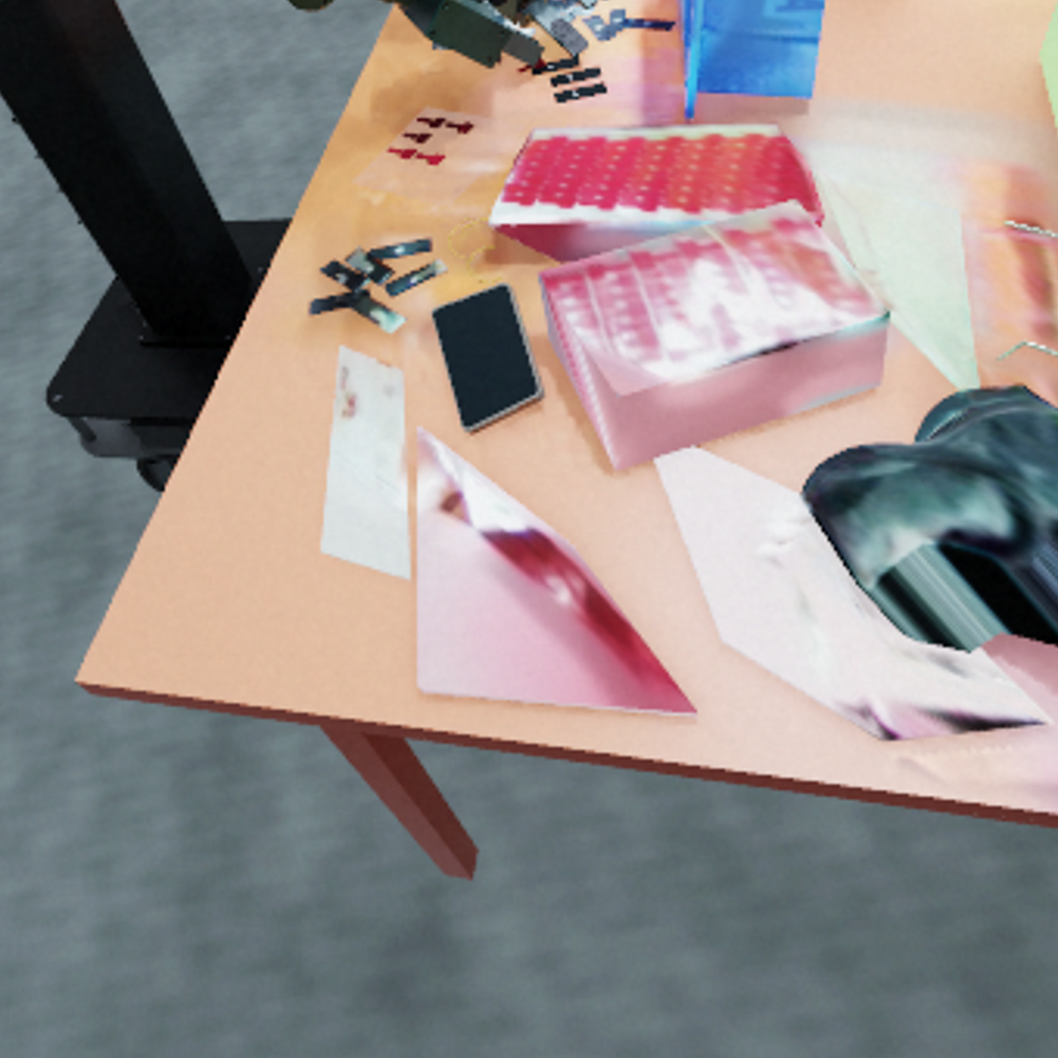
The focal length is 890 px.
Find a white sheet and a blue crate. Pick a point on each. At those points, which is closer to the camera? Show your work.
White sheet: at (751, 577), depth ~ 59.6 cm
Blue crate: at (754, 7), depth ~ 83.2 cm
Depths: 59.6 < 83.2
Answer: white sheet
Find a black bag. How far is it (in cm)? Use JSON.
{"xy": [975, 496], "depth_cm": 54.3}
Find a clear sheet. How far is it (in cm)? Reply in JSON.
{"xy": [393, 172], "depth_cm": 97.0}
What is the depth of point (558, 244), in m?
0.822
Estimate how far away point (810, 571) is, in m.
0.591
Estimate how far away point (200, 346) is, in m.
1.418
